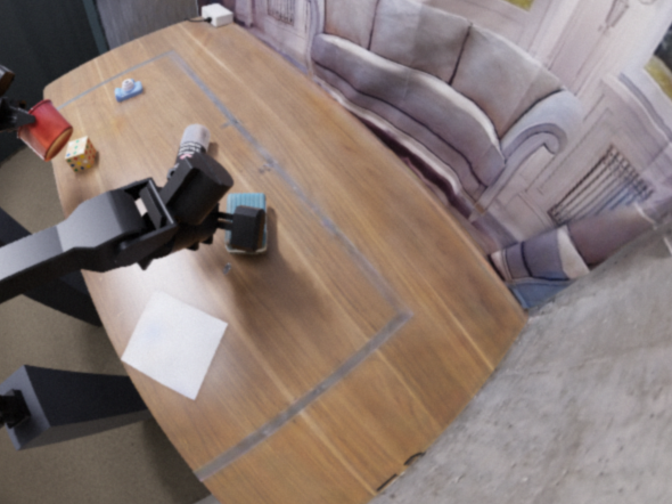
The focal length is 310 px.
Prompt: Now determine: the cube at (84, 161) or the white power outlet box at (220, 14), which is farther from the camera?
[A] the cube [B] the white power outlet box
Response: B

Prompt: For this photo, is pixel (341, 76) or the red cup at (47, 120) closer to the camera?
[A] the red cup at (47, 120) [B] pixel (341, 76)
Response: A

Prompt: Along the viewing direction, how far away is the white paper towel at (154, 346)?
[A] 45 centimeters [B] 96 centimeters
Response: A

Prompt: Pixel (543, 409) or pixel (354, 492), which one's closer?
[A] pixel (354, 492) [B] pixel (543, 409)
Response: B

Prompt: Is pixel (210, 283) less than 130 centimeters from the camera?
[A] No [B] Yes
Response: B

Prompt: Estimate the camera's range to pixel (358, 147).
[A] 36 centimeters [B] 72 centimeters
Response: B

